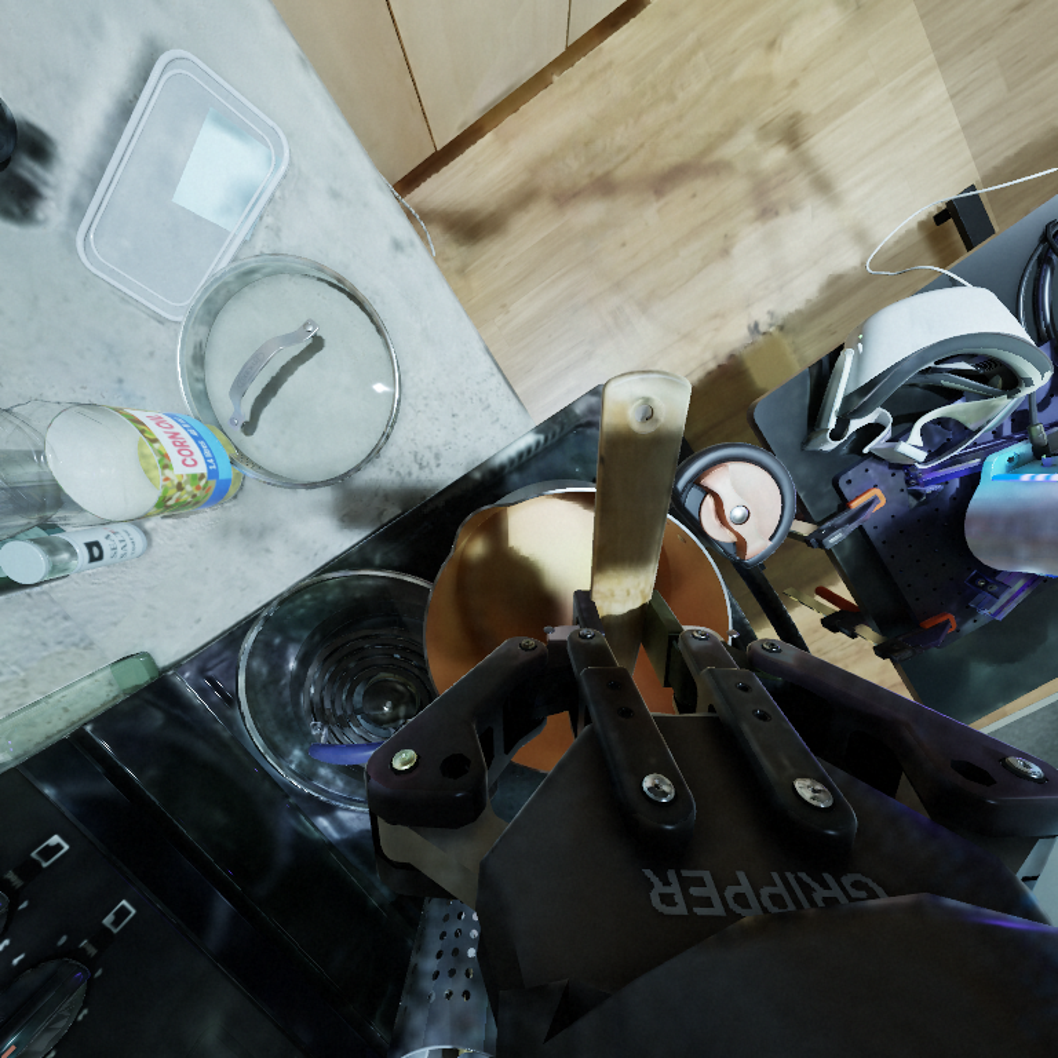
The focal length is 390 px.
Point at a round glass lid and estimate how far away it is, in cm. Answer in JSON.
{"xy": [263, 328], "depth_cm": 37.3}
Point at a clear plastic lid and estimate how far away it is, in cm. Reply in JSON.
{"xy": [197, 157], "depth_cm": 38.5}
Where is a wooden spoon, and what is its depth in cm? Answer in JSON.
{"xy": [638, 542], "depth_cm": 13.9}
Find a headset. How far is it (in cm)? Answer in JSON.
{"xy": [915, 347], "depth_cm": 41.7}
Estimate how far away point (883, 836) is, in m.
0.064
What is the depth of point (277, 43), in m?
0.369
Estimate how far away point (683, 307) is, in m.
1.184
